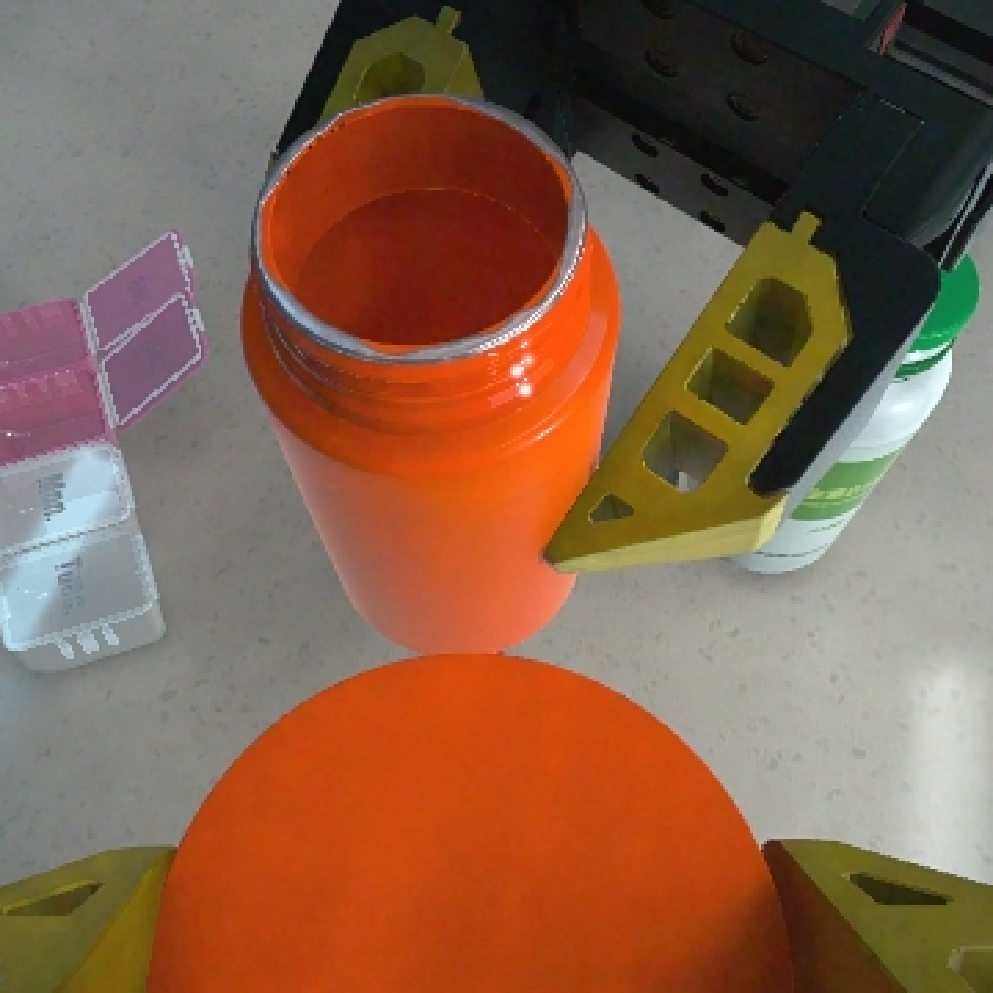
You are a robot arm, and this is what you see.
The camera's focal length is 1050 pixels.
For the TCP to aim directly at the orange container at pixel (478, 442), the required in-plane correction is 2 mm right and 23 mm up.
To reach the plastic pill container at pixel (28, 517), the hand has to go left.
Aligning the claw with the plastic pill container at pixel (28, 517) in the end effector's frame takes 116 mm left and 52 mm down.
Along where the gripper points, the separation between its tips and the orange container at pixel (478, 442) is 52 mm.
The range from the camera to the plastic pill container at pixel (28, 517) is 286 mm.
